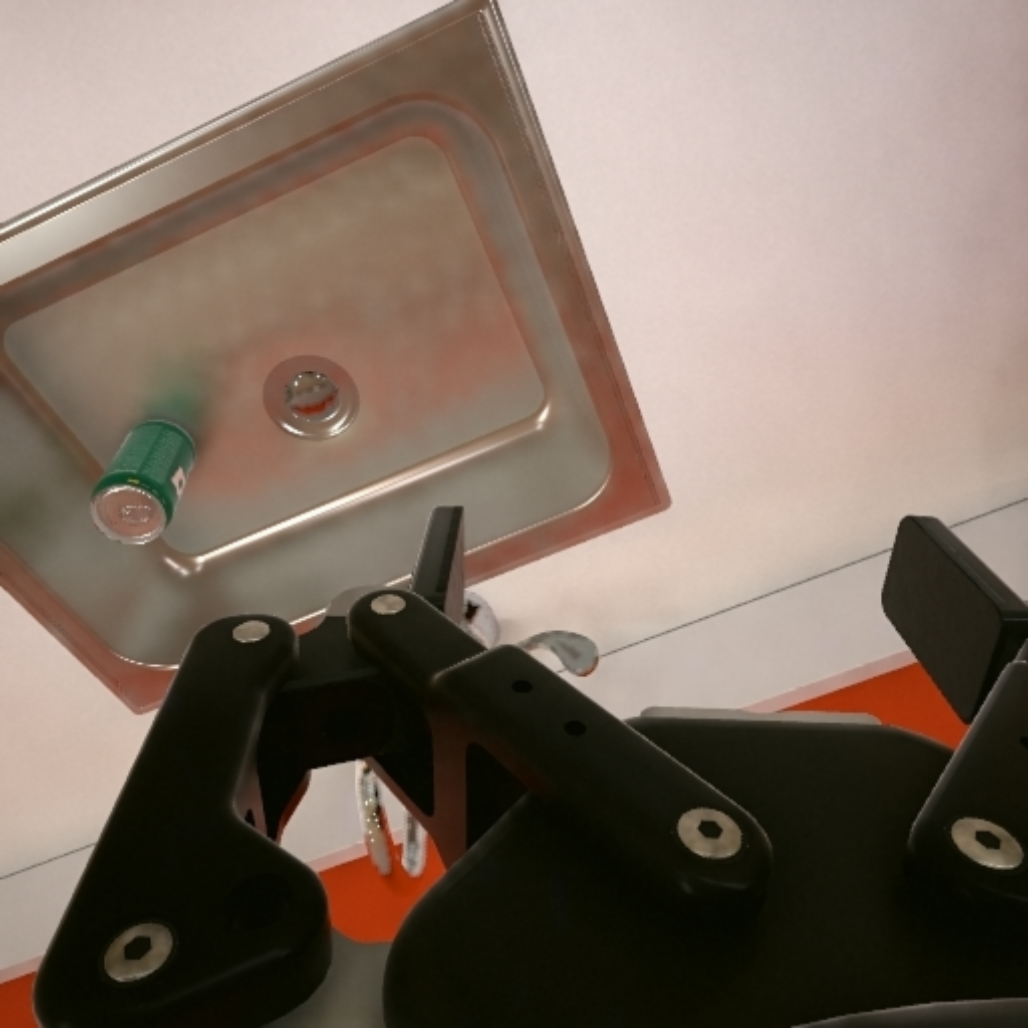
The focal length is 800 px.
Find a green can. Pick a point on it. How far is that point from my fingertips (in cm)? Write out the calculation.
Where the fingertips would meet: at (667, 523), depth ≈ 17.2 cm
Green can: at (147, 492), depth ≈ 56.4 cm
Forward = object depth − fingertip depth = 56.4 − 17.2 = 39.2 cm
Right of the fingertips ≈ -29.2 cm
Down from the fingertips ≈ -1.7 cm
Total distance = √(forward² + right² + down²) = √(39.2² + (-29.2)² + (-1.7)²) = 48.9 cm
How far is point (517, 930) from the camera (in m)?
0.072
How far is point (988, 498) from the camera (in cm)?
64.8
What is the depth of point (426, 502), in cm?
67.6
